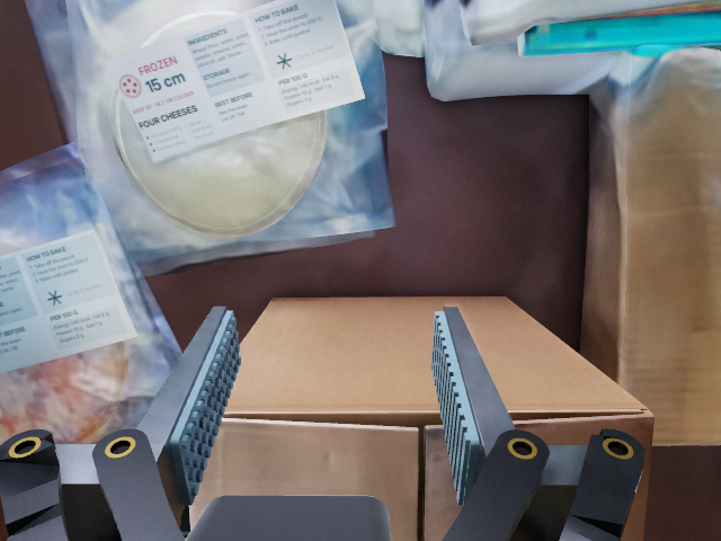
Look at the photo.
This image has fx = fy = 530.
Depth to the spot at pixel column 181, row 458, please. 12.6cm.
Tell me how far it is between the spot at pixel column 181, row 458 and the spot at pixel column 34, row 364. 30.1cm.
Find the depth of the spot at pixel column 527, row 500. 10.2cm.
